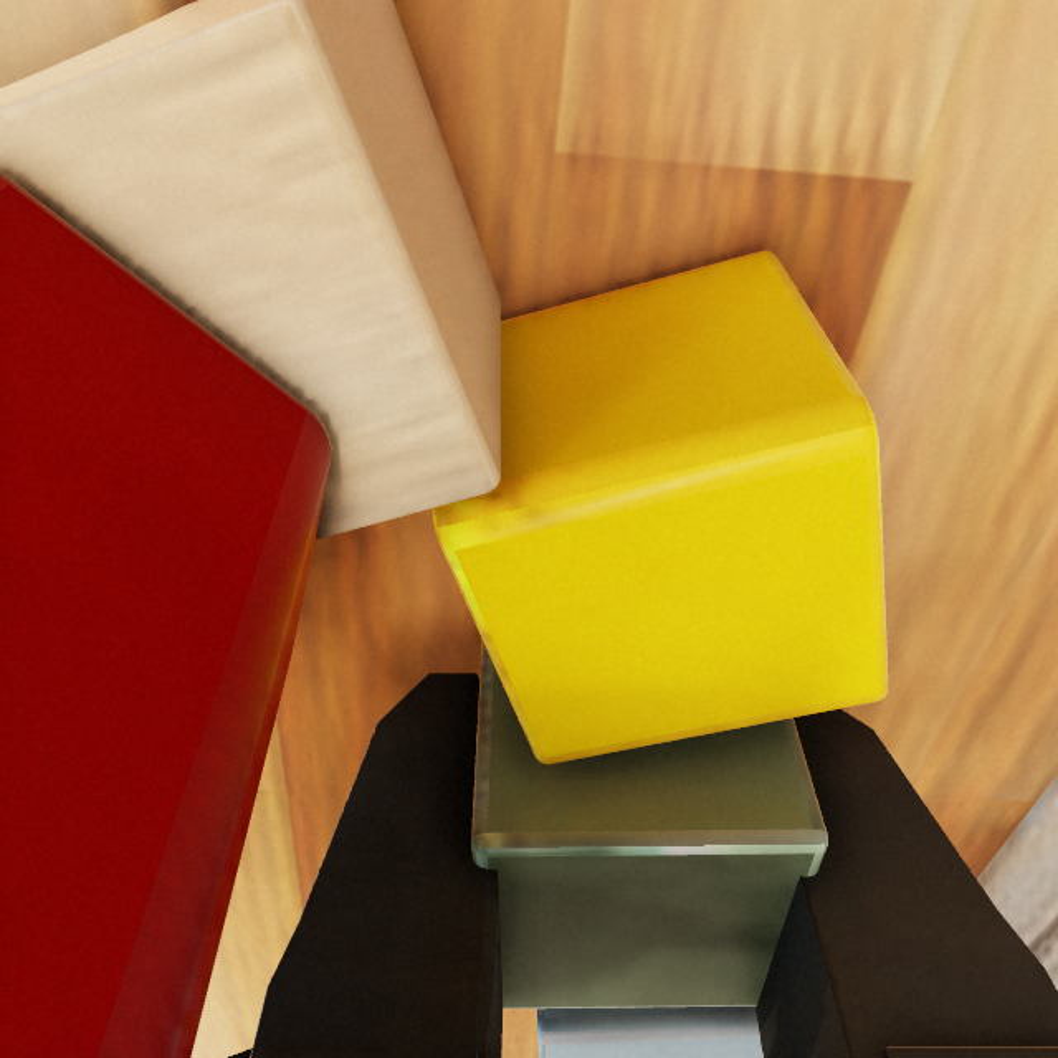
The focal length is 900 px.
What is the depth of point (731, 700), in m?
0.071
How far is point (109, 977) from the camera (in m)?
0.026
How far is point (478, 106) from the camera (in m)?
0.071
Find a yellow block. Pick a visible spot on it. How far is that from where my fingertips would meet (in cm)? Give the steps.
Where the fingertips would meet: at (618, 750), depth ≈ 9.9 cm
Yellow block: at (708, 521), depth ≈ 6.0 cm
Ahead = object depth - fingertip depth = 6.0 - 9.9 = -3.9 cm
Right of the fingertips ≈ 0.2 cm
Down from the fingertips ≈ -2.5 cm
Distance = sqrt(ahead^2 + right^2 + down^2) = sqrt((-3.9)^2 + 0.2^2 + (-2.5)^2) = 4.6 cm
